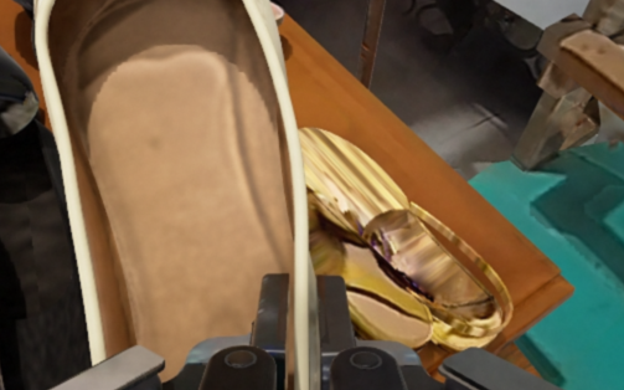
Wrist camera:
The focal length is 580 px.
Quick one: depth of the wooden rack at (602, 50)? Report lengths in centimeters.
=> Approx. 46.8 cm.
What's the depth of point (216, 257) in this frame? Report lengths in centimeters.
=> Approx. 17.6 cm.
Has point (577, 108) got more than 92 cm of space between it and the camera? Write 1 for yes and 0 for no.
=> 0
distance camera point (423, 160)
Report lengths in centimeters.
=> Approx. 50.6 cm.
